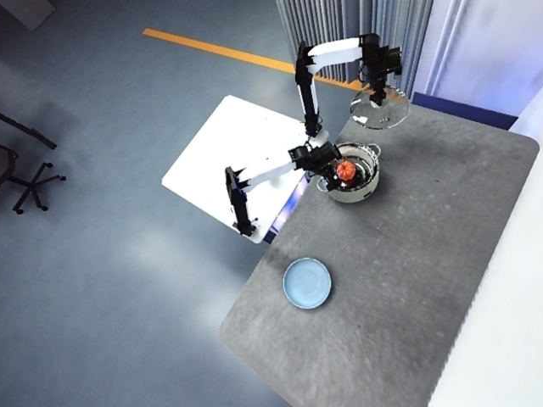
Give the depth of point column 516, row 365 relative to the camera. Round it. Point column 516, row 365 sits about 50 cm away.
Please compare the blue plate near column 310, row 286 and point column 361, row 138 and say which is nearer to the camera. I'd say the blue plate near column 310, row 286.
dist point column 323, row 286 to the blue plate near column 310, row 286? Round it. ~6 cm
